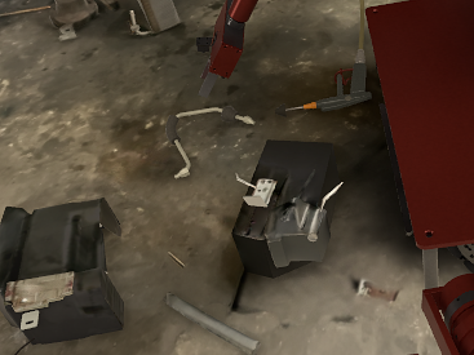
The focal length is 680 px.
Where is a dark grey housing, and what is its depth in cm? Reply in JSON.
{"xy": [61, 282], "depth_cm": 113.2}
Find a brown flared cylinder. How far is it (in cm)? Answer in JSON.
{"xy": [69, 13], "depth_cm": 192.6}
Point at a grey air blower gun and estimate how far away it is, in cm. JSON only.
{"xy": [358, 96], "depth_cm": 149.4}
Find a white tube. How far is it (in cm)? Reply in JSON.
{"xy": [225, 112], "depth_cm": 147.7}
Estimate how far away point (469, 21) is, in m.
1.22
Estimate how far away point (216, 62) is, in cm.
131.5
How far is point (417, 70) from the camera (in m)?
1.14
